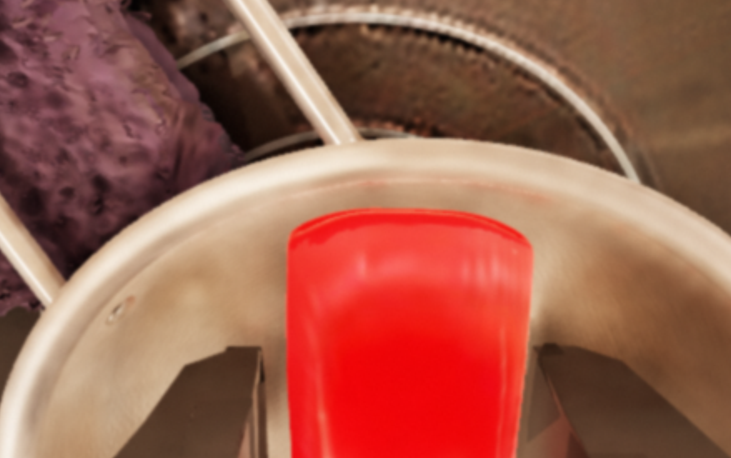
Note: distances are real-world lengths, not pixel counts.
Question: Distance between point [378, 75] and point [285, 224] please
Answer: 23mm

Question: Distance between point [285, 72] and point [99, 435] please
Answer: 59mm

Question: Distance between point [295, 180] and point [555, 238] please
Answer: 41mm

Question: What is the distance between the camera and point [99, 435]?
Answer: 96mm

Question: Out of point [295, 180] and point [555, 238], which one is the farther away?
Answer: point [555, 238]

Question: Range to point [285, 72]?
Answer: 65mm

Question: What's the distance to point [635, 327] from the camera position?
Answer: 101mm

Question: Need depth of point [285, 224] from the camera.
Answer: 92mm

